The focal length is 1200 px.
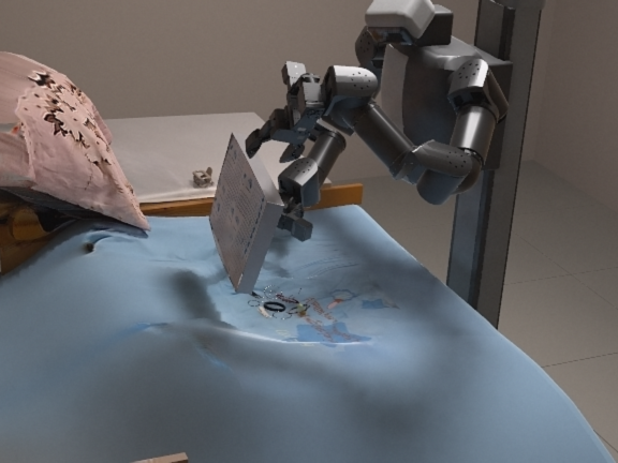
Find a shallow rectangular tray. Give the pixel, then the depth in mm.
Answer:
(254,223), 2714 mm

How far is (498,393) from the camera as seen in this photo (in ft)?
8.509

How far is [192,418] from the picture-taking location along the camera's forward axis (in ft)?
7.779

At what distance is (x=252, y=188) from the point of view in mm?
2762

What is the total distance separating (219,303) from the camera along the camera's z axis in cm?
291.7

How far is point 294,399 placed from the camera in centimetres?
239.6

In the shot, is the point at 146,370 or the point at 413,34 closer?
the point at 146,370

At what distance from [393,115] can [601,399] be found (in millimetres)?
1580

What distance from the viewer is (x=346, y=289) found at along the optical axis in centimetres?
299.7

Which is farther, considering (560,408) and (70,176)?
(70,176)

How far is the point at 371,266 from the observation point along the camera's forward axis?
312.3 centimetres

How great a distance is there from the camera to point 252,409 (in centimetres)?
236.2

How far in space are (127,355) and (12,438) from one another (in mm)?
291

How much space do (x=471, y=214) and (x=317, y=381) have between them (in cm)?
84.2

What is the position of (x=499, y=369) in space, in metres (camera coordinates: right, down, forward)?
(0.427, 0.309, 2.679)

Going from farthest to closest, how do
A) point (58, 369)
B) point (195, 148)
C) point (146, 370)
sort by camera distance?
point (195, 148) > point (58, 369) > point (146, 370)

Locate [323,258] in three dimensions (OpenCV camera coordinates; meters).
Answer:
(0.038, 0.072, 3.153)

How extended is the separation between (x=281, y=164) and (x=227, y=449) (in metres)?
1.400
